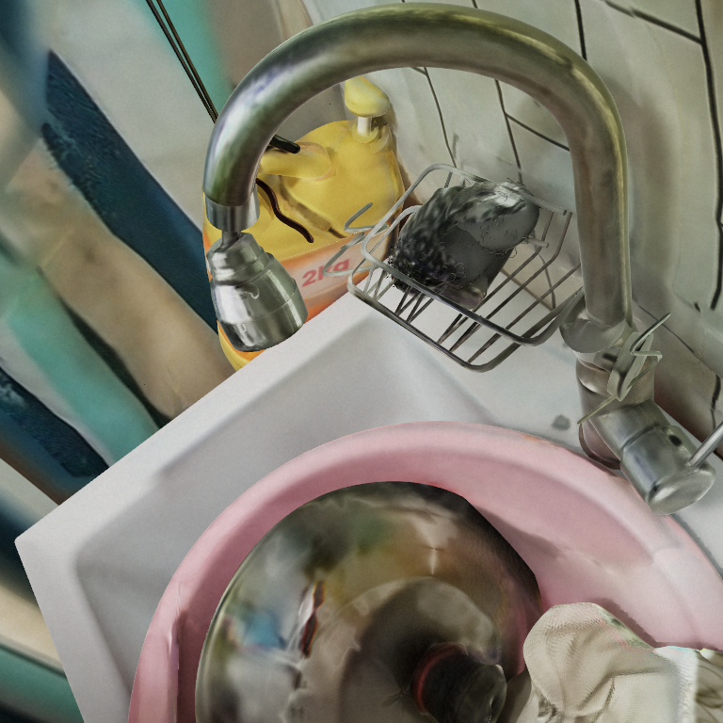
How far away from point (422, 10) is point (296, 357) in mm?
391

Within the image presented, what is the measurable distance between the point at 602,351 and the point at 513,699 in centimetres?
24.5

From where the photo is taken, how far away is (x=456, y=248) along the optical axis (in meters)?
0.486

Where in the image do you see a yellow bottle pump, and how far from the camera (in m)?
(361, 100), 0.588 m

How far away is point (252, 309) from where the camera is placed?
38.8cm

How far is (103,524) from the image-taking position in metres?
0.635

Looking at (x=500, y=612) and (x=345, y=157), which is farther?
(x=345, y=157)

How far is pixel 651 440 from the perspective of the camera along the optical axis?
0.457m

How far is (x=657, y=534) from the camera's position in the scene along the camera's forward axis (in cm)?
48.7

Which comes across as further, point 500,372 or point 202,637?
point 500,372

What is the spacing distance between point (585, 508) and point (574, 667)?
0.095 meters

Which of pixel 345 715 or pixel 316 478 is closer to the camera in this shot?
pixel 345 715

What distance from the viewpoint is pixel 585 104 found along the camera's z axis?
0.325 metres

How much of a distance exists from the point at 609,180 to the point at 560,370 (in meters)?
0.248

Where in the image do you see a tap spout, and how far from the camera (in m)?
[236, 259], 0.382 m

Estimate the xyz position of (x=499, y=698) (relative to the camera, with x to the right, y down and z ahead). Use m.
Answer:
(0.085, 0.208, 0.516)

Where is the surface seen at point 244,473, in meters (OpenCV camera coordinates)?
(-0.096, 0.092, 0.684)

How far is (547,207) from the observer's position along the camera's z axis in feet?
1.567

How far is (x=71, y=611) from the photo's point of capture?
0.598 m
